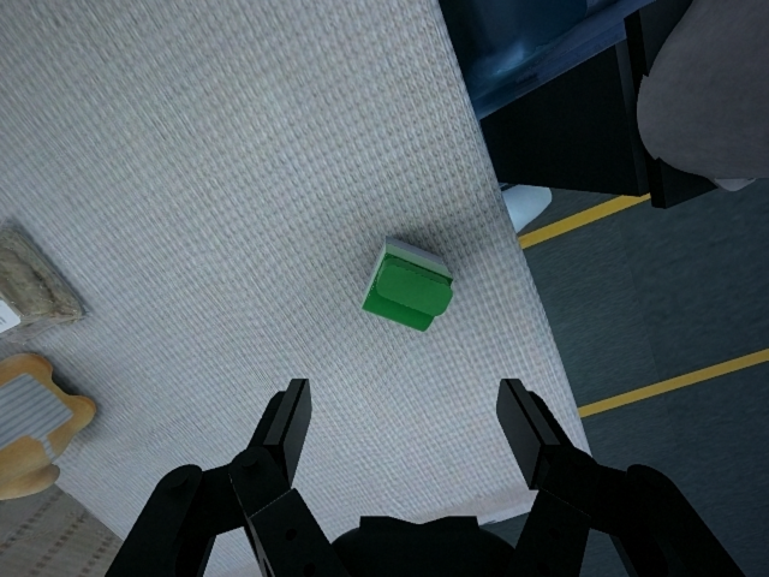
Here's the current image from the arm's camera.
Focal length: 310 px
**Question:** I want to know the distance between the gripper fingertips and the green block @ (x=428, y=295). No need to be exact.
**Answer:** Approx. 11 cm.

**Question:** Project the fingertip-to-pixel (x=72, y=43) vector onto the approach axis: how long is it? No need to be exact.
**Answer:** Approx. 21 cm.

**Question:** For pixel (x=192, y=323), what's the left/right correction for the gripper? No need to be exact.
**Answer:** Left by 24 cm.

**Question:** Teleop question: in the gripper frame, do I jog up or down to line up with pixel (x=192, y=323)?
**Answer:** Down.

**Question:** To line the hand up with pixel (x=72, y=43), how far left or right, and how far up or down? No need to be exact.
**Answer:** Left by 28 cm; up by 19 cm.

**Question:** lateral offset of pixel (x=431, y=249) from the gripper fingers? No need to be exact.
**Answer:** Right by 4 cm.

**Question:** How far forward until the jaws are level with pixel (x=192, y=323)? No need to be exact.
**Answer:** Approx. 21 cm.

